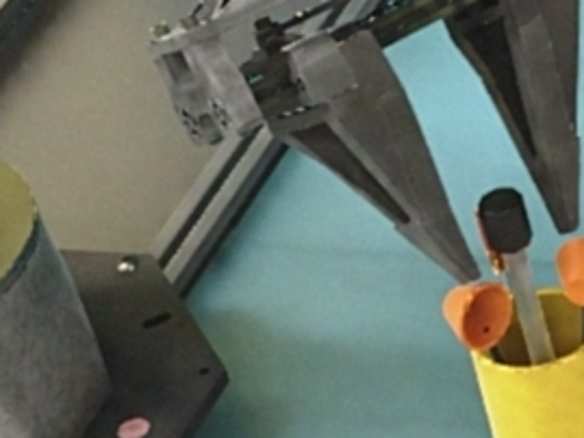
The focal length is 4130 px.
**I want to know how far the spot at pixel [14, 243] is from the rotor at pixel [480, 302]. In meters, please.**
0.16 m

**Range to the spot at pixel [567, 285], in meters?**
1.32 m

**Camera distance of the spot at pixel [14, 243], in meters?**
1.38 m

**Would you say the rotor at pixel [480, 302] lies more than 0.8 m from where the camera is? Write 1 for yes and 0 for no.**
1

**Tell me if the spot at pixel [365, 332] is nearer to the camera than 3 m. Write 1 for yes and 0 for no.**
1

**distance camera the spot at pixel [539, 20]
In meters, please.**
1.30 m

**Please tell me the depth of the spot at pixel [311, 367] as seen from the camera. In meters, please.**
1.47 m

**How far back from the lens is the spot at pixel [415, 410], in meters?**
1.44 m

